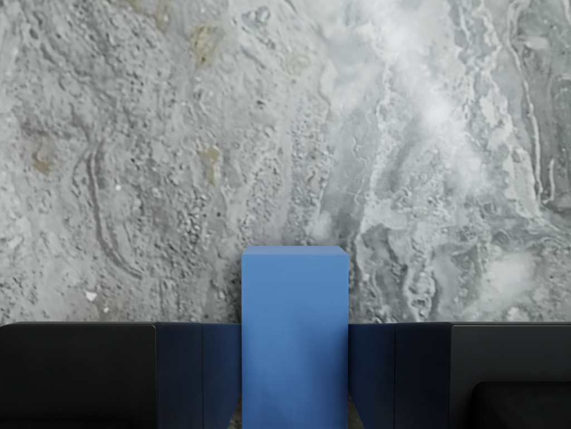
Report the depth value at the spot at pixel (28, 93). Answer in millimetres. 129 millimetres.
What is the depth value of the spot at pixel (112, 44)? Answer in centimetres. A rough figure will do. 13 centimetres.
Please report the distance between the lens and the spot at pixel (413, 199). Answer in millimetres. 130 millimetres.
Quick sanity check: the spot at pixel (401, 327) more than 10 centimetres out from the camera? No.
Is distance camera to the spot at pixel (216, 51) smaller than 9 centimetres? No.
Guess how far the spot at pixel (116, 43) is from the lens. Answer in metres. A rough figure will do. 0.13 metres.
